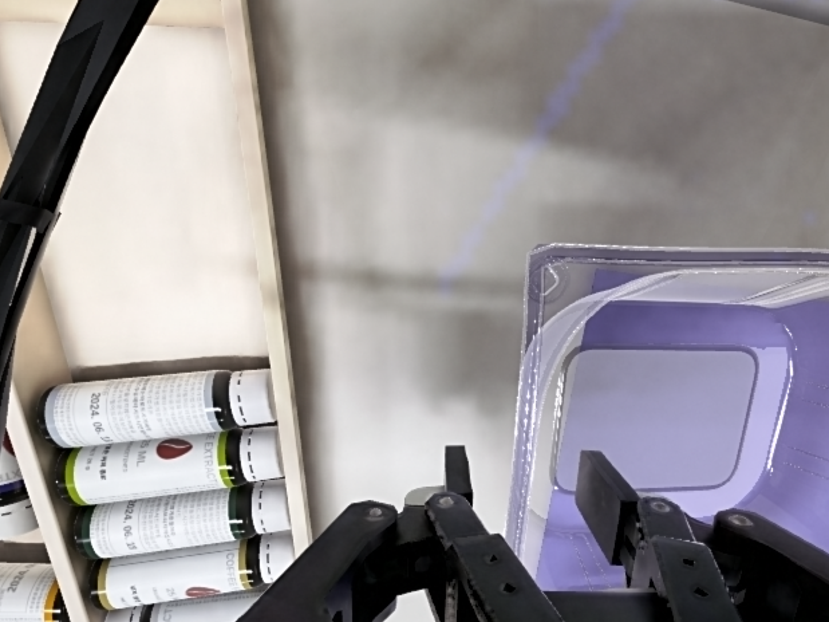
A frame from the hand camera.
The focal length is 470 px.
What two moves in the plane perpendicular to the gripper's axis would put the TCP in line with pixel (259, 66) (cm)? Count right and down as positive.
(-9.3, -14.2)
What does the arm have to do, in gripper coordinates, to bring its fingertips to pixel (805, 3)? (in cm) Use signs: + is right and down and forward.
(+12.5, -17.7, +7.0)
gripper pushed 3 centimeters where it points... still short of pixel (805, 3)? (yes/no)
Yes.
